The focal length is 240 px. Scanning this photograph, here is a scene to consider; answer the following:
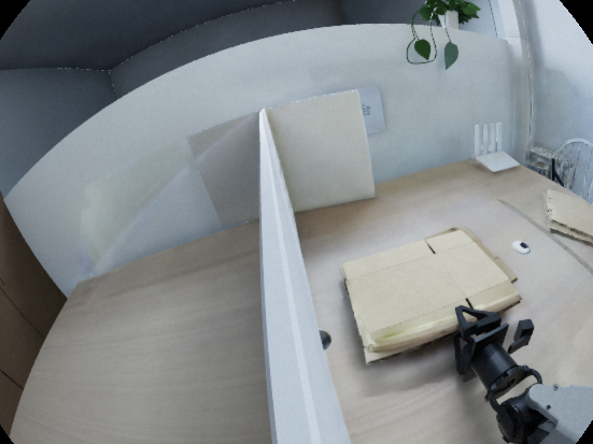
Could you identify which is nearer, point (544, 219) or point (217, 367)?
point (217, 367)

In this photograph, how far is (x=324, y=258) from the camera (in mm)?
659

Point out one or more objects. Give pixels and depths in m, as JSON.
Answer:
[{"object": "flat carton", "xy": [392, 312], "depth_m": 0.395}, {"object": "white router", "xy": [489, 162], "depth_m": 0.838}, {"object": "white divider board", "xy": [268, 161], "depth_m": 0.096}]

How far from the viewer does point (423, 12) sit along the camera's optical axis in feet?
2.570

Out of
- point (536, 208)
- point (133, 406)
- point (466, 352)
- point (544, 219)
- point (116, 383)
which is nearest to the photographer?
point (466, 352)

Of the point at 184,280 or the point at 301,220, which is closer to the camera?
the point at 184,280

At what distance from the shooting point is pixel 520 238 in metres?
0.489

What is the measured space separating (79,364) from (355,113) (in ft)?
4.063

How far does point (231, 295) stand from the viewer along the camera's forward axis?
0.620 metres

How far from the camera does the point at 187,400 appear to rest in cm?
36.7

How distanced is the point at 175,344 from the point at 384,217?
2.345 feet

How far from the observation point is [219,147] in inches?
31.64

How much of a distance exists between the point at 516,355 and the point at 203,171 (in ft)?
3.447

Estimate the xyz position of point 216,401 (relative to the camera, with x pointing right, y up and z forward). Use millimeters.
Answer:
(-155, -347, 362)

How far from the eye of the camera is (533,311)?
1.034ft

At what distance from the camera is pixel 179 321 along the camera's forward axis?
56.9cm

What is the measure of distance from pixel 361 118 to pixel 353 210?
318mm

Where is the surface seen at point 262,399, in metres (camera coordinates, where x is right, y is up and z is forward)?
(-0.063, -0.323, 0.357)
